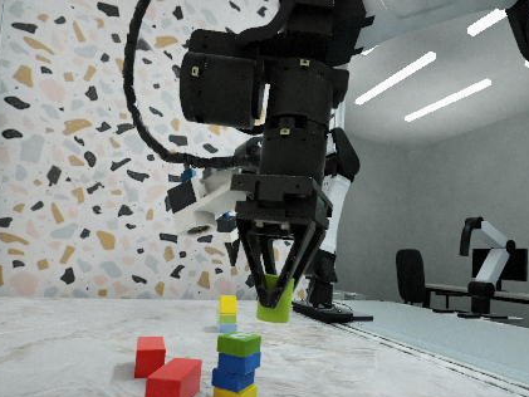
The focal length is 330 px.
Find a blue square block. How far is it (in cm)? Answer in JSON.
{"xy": [254, 363], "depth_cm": 29.1}
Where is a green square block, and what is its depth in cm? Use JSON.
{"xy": [231, 339], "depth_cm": 28.3}
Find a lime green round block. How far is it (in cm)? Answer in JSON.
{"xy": [278, 313], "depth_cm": 26.9}
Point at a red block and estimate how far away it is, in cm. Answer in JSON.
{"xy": [160, 393], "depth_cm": 26.0}
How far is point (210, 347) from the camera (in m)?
0.468
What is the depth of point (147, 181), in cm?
97.6
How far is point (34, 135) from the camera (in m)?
0.851
